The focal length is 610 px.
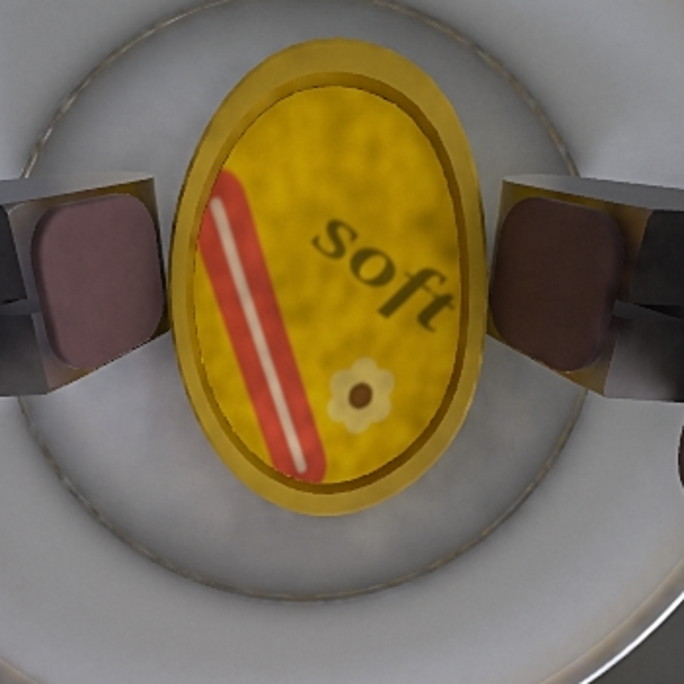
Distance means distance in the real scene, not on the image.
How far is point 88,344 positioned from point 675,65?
131 millimetres

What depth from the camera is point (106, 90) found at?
18.3 centimetres

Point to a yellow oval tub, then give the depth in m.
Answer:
(292, 374), 0.136 m

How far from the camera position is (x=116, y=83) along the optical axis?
7.19 inches

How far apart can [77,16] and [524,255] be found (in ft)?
0.417

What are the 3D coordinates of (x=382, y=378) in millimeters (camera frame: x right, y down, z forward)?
(9, 9, 137)

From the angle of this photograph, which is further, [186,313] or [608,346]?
[186,313]

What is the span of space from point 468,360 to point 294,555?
3.42 inches

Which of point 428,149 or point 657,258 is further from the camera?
point 428,149

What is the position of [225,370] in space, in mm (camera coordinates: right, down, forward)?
(-26, 7, 135)

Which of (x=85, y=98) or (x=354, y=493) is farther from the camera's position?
(x=85, y=98)

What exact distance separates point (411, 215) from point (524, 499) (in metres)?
0.097

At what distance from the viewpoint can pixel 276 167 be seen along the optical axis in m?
0.132

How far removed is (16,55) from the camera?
0.158m

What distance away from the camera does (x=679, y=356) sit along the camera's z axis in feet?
0.357

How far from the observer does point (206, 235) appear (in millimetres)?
132

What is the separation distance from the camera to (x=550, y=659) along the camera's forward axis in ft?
0.385

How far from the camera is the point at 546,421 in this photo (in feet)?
0.601
